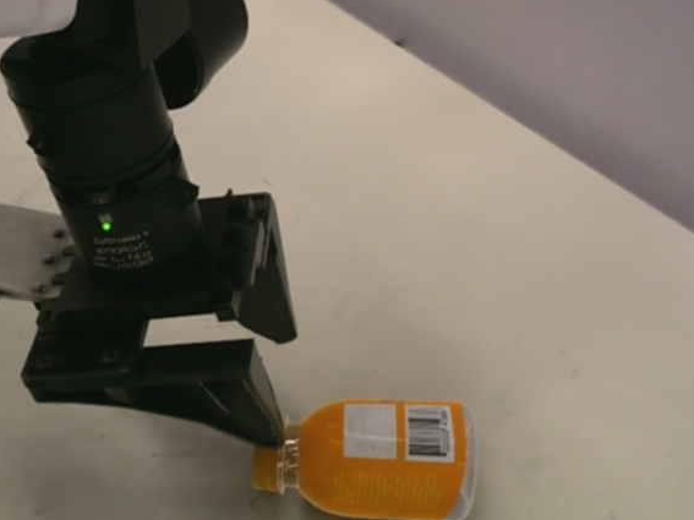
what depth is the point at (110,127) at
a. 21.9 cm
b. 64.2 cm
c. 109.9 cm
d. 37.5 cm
d.
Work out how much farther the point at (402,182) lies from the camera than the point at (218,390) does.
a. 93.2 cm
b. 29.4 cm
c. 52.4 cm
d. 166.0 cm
b.
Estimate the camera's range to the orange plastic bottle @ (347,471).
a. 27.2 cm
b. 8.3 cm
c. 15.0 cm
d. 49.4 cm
d.
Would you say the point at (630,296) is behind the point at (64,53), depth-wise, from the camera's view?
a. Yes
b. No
a.
